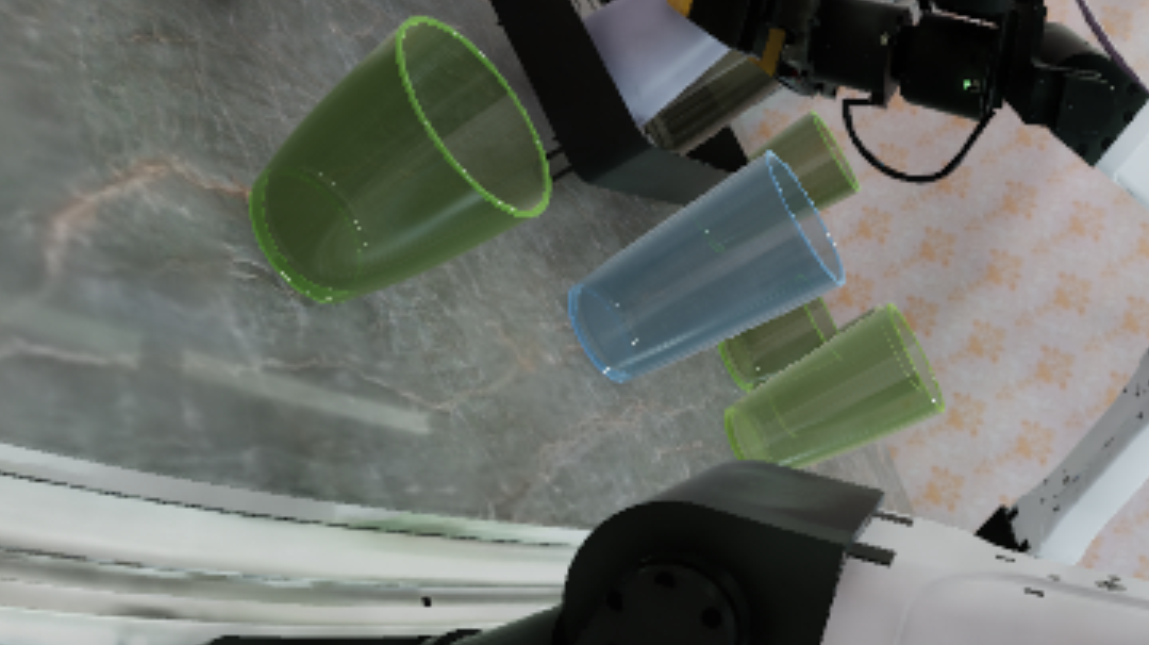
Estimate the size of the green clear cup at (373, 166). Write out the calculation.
True span: about 11.5 cm
Edge pixels: (252, 227), (516, 95)
Span in the image = sqrt((516 - 252)^2 + (227 - 95)^2) = 295 px
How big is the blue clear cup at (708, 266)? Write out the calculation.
True span: about 15.7 cm
Edge pixels: (575, 333), (816, 212)
Span in the image = sqrt((816 - 575)^2 + (333 - 212)^2) = 270 px
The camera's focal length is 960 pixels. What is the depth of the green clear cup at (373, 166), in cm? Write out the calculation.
Distance from the camera = focal length * true span / span in the image = 960 * 11.5 / 295 = 37.4 cm
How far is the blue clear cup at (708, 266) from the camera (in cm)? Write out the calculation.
Distance from the camera = focal length * true span / span in the image = 960 * 15.7 / 270 = 55.8 cm
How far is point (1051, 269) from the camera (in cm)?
108.8
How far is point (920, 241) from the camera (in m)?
1.20
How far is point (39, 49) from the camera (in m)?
0.28
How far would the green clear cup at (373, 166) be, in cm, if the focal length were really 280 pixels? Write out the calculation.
Distance from the camera = focal length * true span / span in the image = 280 * 11.5 / 295 = 10.9 cm
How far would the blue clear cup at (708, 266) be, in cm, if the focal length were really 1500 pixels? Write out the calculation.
Distance from the camera = focal length * true span / span in the image = 1500 * 15.7 / 270 = 87.2 cm
